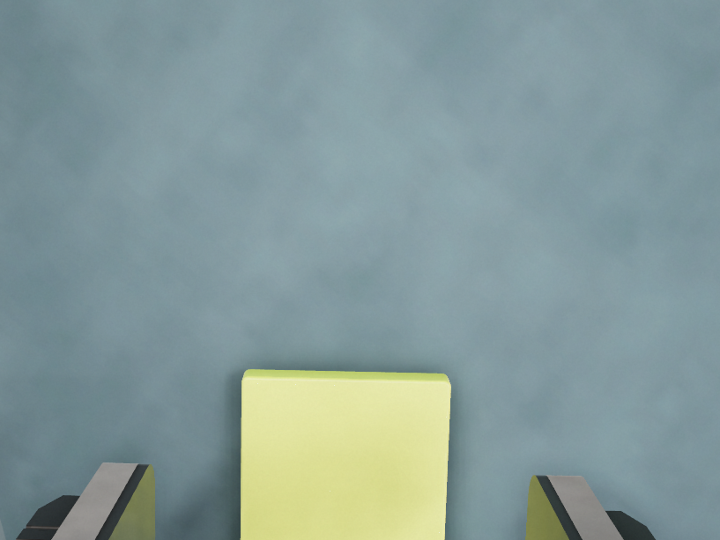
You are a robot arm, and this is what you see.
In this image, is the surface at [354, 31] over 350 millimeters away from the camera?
No.
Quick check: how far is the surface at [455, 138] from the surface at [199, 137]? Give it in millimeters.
Around 43 millimeters.
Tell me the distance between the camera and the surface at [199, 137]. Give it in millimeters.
Looks like 176 millimeters.
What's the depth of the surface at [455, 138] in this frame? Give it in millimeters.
Somewhere near 177 millimeters.
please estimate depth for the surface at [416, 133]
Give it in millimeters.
177 millimeters.
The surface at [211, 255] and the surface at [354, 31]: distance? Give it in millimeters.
Somewhere around 44 millimeters.
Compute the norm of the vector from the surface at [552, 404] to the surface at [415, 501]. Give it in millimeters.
It's about 29 millimeters.
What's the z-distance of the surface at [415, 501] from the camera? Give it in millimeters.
183 millimeters from the camera.
